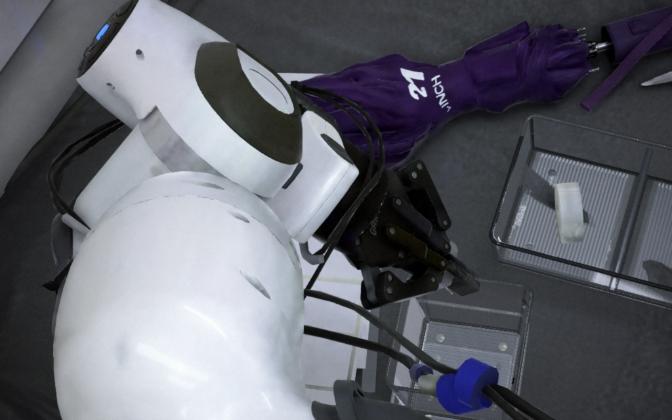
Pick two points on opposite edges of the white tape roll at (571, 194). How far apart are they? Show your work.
True size ≈ 5.2 cm
Opposite edges: (566, 183), (571, 242)
Size in the image = √((571 - 566)² + (242 - 183)²) = 59 px
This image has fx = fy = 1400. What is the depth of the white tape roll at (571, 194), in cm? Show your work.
Depth = focal length × true size / size in the image = 1400 × 5.2 / 59 = 123.4 cm
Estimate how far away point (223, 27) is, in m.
1.373
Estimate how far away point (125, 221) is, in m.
0.606
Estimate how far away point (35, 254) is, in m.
1.293
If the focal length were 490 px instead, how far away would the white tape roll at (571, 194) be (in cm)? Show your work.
Depth = focal length × true size / size in the image = 490 × 5.2 / 59 = 43.2 cm
